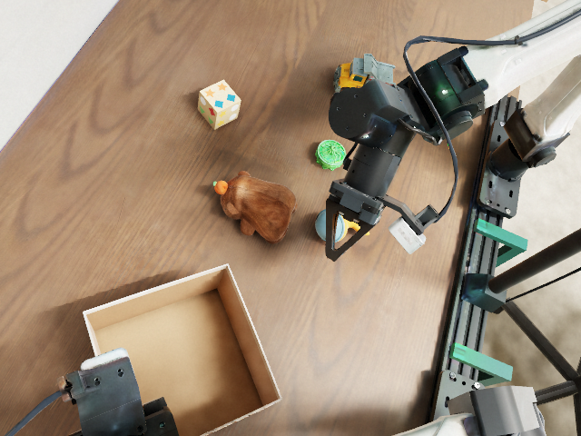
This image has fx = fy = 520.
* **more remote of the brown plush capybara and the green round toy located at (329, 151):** the green round toy
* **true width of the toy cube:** 6.8 centimeters
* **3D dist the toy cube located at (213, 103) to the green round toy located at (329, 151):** 20.8 centimeters
